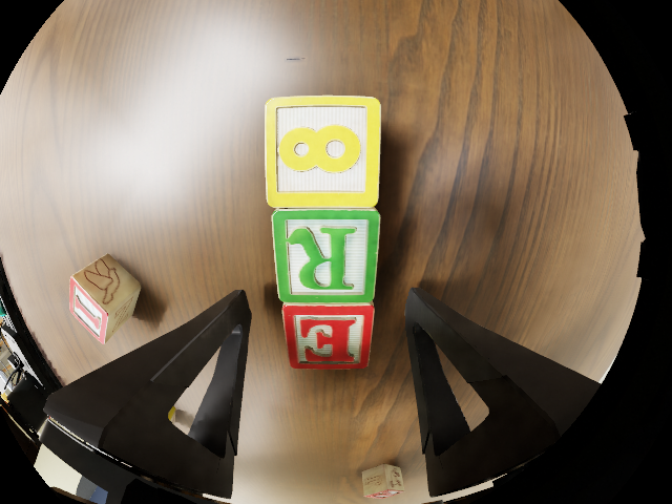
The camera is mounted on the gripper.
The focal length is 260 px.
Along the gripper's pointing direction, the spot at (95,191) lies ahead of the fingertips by 23 mm.
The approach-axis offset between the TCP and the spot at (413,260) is 13 mm.
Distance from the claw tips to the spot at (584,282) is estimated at 176 mm.
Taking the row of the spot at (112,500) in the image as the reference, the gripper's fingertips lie above it.
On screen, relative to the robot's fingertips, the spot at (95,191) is higher.
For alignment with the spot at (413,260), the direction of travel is right.
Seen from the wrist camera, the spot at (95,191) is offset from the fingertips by 123 mm left.
